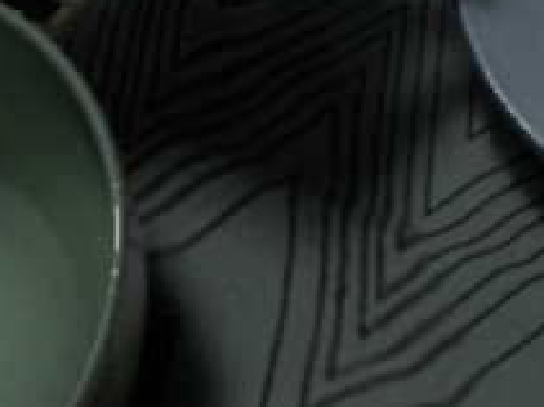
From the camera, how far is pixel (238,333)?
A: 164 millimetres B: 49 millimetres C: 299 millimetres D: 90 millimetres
C
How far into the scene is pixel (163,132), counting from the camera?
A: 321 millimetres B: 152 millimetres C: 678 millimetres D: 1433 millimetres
A
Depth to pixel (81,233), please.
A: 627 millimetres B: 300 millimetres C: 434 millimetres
B
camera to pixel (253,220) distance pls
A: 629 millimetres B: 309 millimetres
B
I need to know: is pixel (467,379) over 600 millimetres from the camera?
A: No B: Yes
A
